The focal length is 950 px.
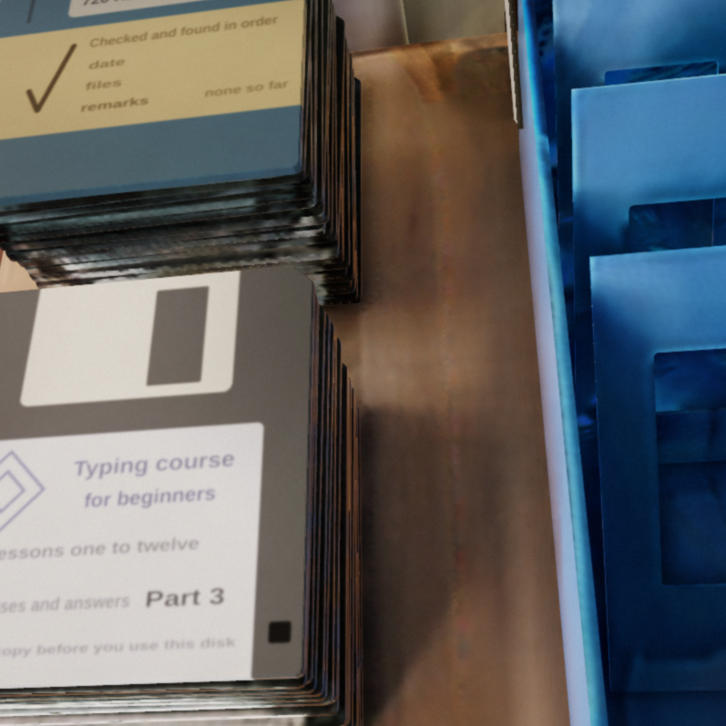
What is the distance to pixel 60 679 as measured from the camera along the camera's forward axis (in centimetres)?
18.9

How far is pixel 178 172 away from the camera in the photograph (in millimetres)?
240

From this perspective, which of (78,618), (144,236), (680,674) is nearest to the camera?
(78,618)

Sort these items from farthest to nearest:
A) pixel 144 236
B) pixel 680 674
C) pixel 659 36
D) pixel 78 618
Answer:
pixel 144 236 > pixel 659 36 > pixel 680 674 > pixel 78 618

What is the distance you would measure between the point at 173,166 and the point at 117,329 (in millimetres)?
45

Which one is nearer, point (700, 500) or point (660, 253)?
point (660, 253)

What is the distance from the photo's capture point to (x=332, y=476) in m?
0.223

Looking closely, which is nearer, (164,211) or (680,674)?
(680,674)

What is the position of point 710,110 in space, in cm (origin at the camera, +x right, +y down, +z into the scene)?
(7.5, -5.5, 20.6)

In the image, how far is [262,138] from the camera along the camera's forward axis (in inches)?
9.49

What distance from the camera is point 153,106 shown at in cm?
25.3

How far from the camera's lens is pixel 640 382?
0.680 feet

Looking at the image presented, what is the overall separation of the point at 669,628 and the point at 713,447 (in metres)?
0.051

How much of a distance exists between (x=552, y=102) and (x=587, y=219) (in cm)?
9.1

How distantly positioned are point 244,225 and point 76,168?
0.148ft

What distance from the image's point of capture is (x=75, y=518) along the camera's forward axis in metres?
0.206

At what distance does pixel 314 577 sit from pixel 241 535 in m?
0.018

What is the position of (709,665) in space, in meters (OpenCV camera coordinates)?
(0.081, 0.071, 0.219)

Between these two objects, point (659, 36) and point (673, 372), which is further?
point (673, 372)

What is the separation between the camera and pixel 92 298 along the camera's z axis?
234mm

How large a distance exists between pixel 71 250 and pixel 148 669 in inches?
5.03

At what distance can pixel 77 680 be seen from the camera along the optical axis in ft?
0.618

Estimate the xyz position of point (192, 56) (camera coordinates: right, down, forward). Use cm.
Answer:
(-4.6, -8.3, 25.9)
